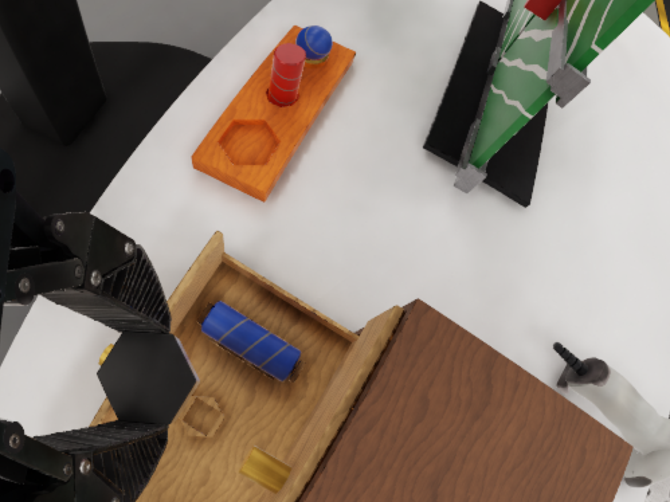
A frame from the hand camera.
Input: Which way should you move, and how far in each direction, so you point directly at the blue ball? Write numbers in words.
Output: Right by seven centimetres and up by twenty-seven centimetres
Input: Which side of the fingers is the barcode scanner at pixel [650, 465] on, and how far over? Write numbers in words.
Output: Right by thirty-six centimetres
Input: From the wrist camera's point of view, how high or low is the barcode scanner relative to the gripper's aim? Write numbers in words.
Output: Down by nine centimetres
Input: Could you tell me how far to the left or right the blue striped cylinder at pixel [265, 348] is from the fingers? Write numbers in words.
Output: Right by four centimetres
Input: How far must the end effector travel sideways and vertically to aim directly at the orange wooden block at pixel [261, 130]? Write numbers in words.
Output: Right by two centimetres and up by twenty centimetres
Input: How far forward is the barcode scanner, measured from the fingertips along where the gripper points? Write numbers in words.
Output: Sixteen centimetres
